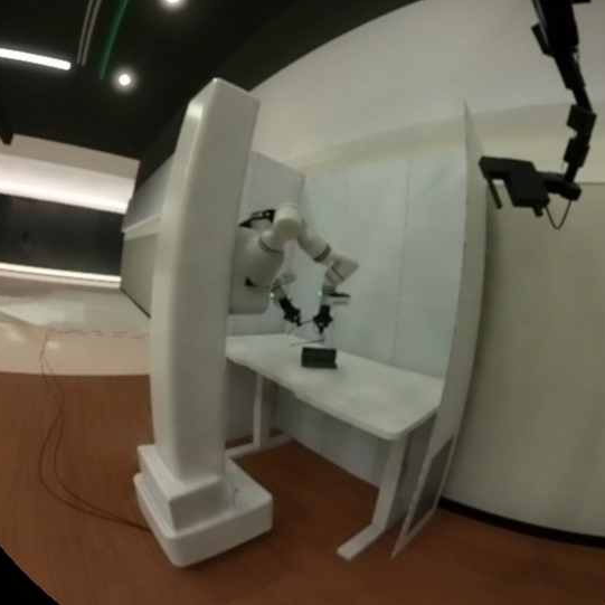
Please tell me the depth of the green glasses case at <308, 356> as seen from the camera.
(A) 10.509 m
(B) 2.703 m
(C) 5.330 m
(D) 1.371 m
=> D
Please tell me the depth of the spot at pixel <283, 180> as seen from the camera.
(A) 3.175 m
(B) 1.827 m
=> B
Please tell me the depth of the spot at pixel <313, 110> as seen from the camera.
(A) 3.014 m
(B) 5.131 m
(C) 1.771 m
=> C
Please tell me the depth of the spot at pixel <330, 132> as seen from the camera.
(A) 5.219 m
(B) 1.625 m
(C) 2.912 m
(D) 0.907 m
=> B
